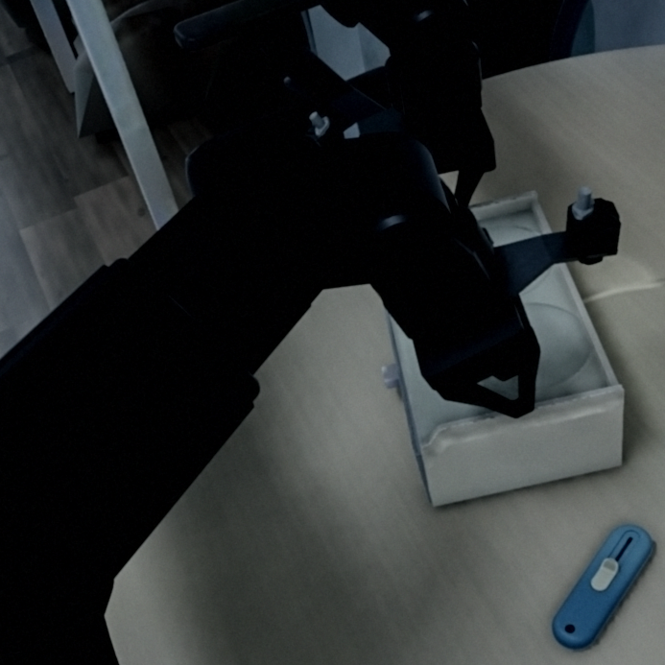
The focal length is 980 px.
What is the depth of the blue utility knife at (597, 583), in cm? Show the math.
Physical size ≈ 3.0 cm
Endpoints: (582, 573), (621, 599)
Size in pixels = √((621 - 582)² + (599 - 573)²) = 47 px
Distance = focal length · physical size / size in pixels = 980 · 3.0 / 47 = 62.6 cm
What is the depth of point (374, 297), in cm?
90.8
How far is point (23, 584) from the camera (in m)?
0.341
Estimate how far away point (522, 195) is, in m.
0.827
